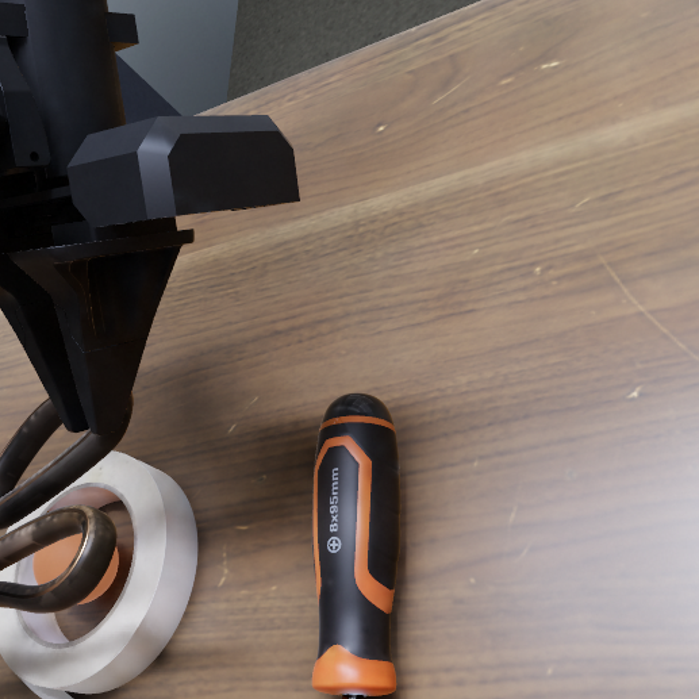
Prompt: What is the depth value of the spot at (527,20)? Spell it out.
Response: forty-seven centimetres

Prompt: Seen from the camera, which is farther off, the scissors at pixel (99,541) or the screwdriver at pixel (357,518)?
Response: the screwdriver

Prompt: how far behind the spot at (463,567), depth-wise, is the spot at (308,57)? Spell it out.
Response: one hundred fifty-nine centimetres

